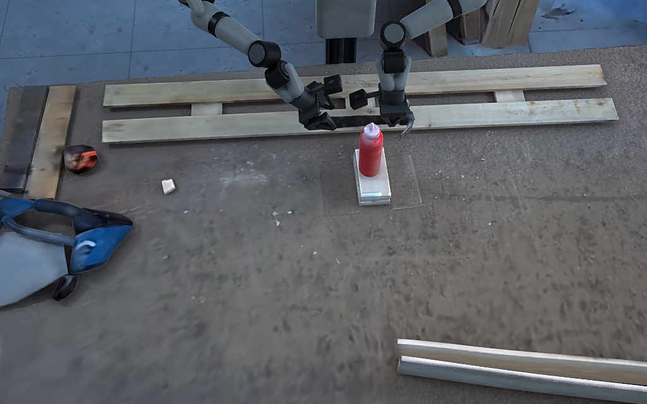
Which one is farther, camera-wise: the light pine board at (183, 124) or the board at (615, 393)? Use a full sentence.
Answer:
Of the light pine board at (183, 124) and the board at (615, 393), the one sitting further away is the light pine board.
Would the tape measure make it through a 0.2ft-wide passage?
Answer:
No
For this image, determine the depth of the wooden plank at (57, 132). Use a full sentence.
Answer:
The z-distance from the camera to the wooden plank at (57, 132) is 7ft.
